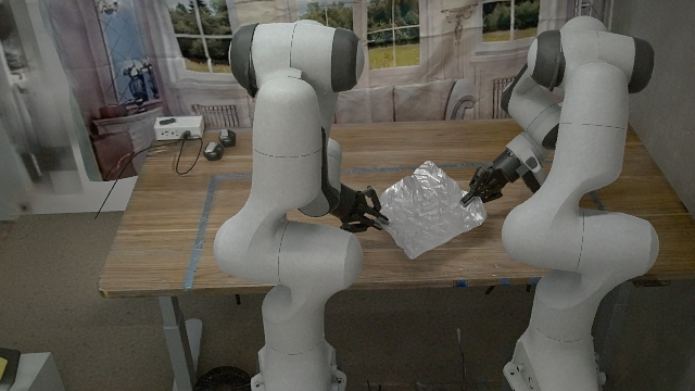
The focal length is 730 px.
Given the white box at (174, 129) and the aluminum foil at (439, 222), return the one closer to the camera.
=> aluminum foil
Given the surface at (84, 175) and the surface at (177, 315), return the one closer to the camera.
=> surface at (177, 315)
Given the surface at (202, 229) and the surface at (129, 128), return the one closer to the camera.
=> surface at (202, 229)
What's the distance to the surface at (457, 84) from the camera position? I need it in m.
=> 2.25
What's the distance to the surface at (624, 348) from the camera position? I need it in m.
=> 2.32
